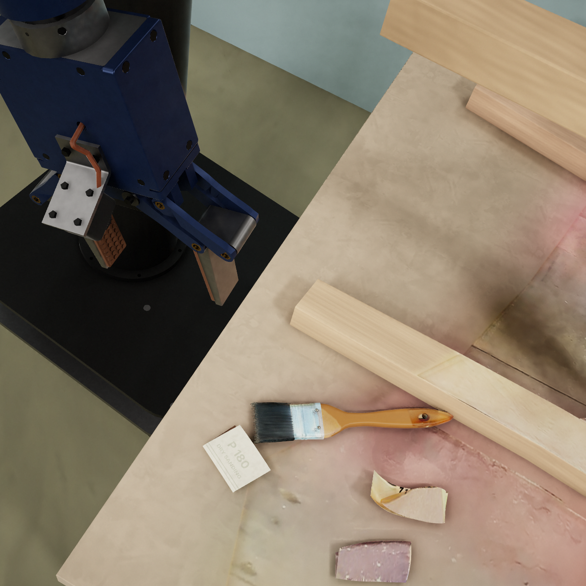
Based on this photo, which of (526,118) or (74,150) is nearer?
(74,150)

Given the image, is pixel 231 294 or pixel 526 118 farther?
pixel 231 294

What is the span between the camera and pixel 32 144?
0.423 meters

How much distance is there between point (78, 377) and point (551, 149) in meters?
0.866

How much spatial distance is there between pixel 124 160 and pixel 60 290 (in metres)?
1.042

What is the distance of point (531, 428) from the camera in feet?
2.628

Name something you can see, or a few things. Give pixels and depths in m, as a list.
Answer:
- orange handled paint brush (324, 415): 0.803 m

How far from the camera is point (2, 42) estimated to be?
1.216 feet

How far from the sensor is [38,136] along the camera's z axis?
0.414m

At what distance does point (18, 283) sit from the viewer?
138.0 centimetres

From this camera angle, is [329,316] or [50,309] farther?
[50,309]

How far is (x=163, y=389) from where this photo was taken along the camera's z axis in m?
1.318

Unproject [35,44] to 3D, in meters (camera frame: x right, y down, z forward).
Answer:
(-0.113, -0.109, 0.353)

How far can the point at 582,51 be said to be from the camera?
1.645 ft

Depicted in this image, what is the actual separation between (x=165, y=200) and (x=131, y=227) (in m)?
0.913

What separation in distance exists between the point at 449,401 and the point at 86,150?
52.8 cm

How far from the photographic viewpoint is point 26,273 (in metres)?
1.393

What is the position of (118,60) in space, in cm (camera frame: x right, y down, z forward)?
(-7.5, -10.1, 34.9)
